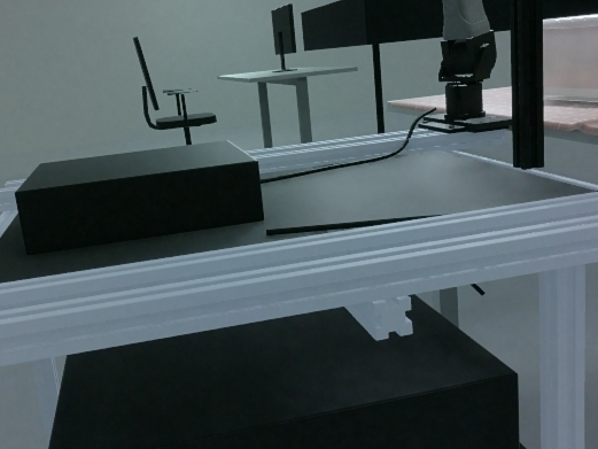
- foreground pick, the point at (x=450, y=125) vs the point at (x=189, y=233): the point at (x=189, y=233)
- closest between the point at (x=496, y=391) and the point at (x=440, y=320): the point at (x=496, y=391)
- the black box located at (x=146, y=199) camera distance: 73 centimeters
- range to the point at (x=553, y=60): 133 centimeters
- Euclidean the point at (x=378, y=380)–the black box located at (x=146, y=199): 32 centimeters
